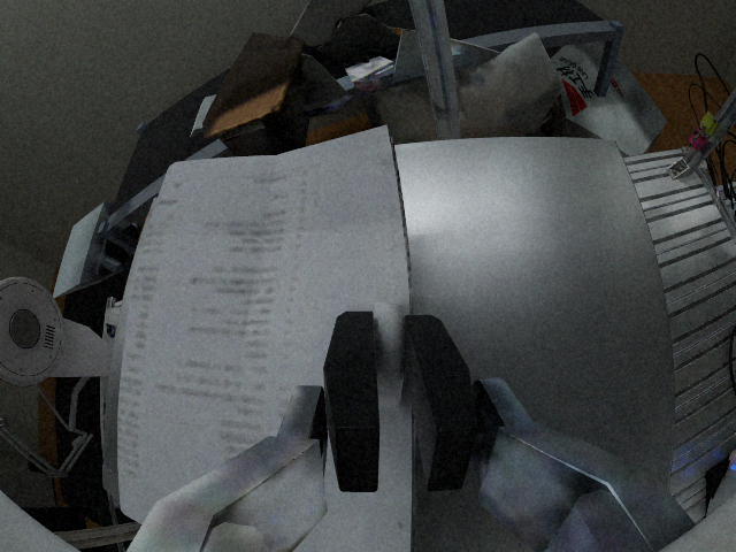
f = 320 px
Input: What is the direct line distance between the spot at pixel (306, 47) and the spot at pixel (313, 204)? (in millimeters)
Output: 1120
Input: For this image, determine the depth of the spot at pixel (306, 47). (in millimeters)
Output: 934
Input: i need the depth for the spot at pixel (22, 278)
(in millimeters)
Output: 365
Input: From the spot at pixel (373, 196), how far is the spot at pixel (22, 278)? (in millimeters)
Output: 714
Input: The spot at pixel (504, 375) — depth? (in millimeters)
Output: 150
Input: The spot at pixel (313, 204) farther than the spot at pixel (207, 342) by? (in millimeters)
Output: 21
